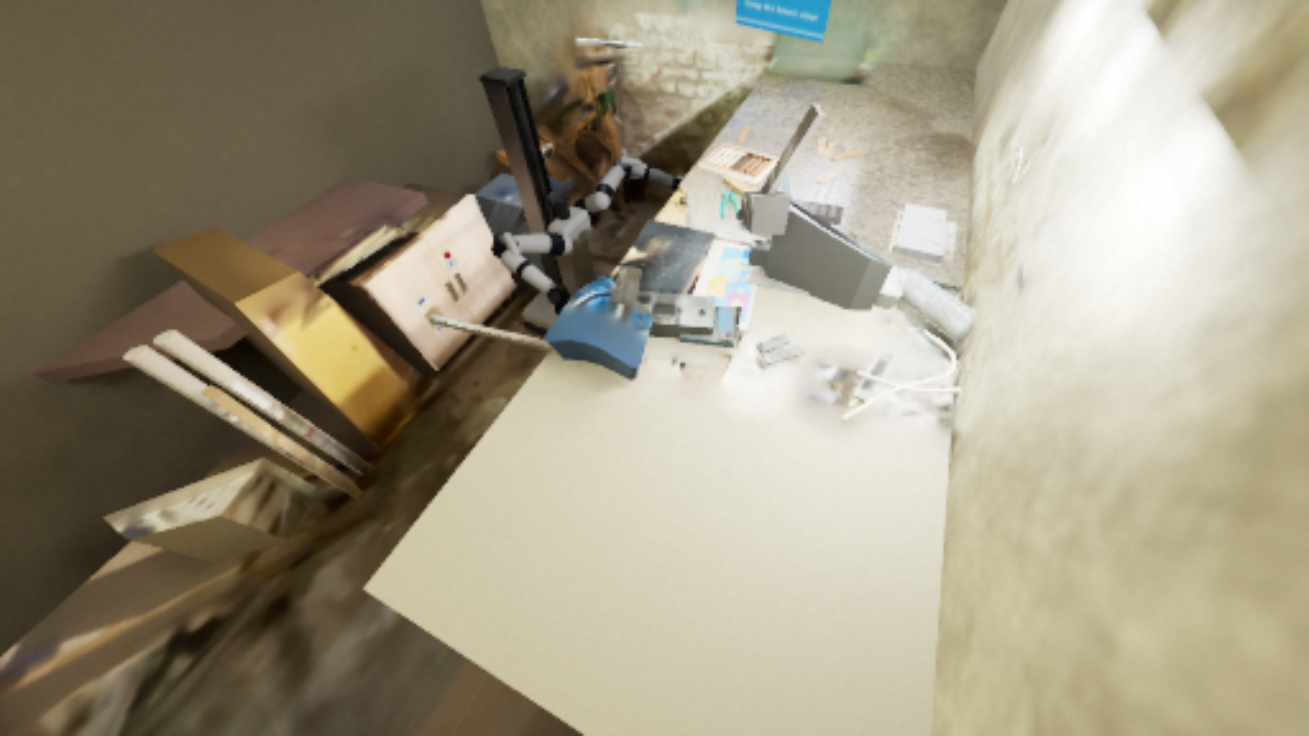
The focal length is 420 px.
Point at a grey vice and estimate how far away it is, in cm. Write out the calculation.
Location: (717, 330)
Edge pixels: (613, 290), (735, 337)
Apparent size = √((735 − 613)² + (337 − 290)²) = 131 px
Real size ≈ 32.6 cm
Distance from the camera = focal length × real size / apparent size = 420 × 32.6 / 131 = 104.5 cm
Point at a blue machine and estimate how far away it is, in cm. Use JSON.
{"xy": [614, 336], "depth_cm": 97.1}
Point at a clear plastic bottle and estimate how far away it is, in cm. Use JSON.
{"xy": [921, 295], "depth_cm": 103.7}
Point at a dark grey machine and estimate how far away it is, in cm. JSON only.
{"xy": [811, 254], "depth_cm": 105.6}
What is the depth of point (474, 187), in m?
2.83
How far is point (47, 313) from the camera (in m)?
1.41
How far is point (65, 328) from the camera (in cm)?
145.0
